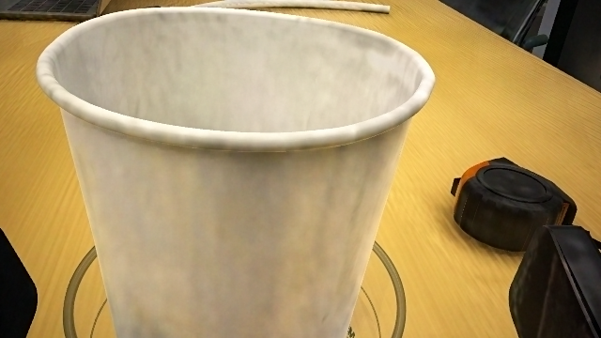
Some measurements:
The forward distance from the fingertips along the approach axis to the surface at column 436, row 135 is 32.7 centimeters.
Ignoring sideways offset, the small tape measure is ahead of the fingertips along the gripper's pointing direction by 18.1 centimeters.
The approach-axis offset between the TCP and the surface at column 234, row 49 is 7.1 centimeters.
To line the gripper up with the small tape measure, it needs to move 14.5 centimeters right.
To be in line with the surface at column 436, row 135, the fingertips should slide 13.7 centimeters right.
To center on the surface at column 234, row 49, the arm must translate left.
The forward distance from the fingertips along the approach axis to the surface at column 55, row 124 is 30.2 centimeters.
